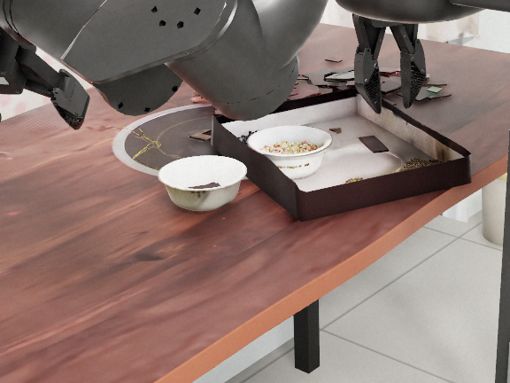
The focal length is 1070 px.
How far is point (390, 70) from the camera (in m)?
1.780
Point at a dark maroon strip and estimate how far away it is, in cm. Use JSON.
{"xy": [365, 140], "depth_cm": 150.1}
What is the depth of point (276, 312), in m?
1.109
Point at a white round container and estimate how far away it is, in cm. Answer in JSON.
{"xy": [178, 181], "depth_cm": 136.5}
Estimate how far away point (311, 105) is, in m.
1.573
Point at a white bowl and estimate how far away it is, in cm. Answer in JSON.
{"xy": [274, 134], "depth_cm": 144.4}
